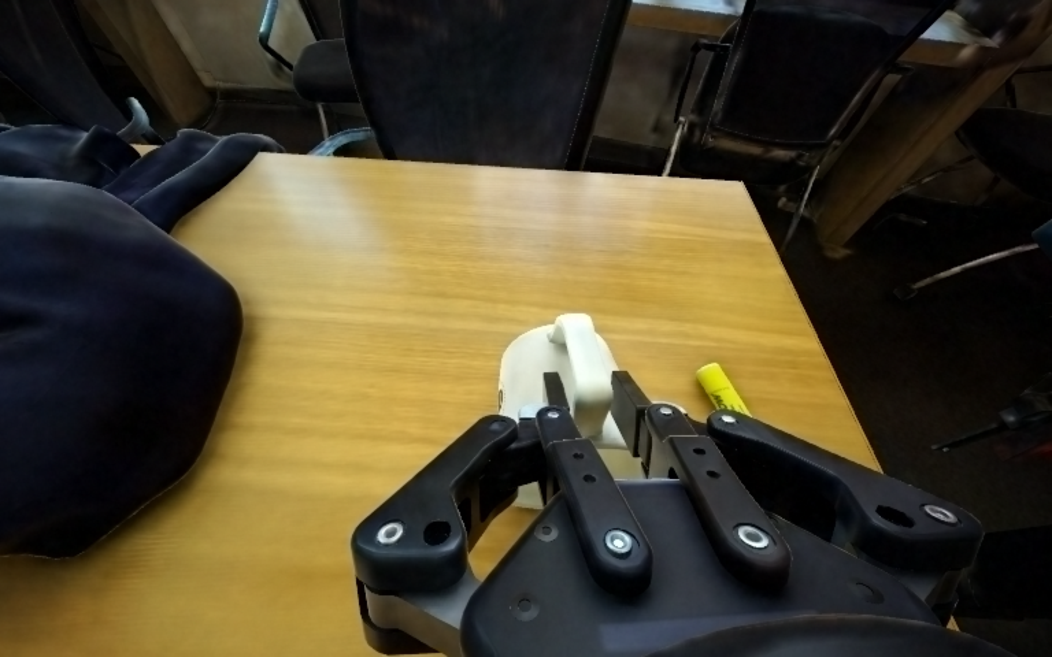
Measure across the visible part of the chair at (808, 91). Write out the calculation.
Physical span ≈ 48.2 cm
Endpoints: (724, 34), (857, 124)
Span in pixels = sqrt((857 - 724)^2 + (124 - 34)^2) = 161 px
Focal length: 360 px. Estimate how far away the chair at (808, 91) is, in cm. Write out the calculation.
Depth = focal length * physical span / span in pixels = 360 * 48.2 / 161 = 107.8 cm
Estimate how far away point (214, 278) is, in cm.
29.7
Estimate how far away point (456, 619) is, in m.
0.067
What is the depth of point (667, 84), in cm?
149.1
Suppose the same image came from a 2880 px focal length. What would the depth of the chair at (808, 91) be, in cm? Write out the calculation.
Depth = focal length * physical span / span in pixels = 2880 * 48.2 / 161 = 862.2 cm
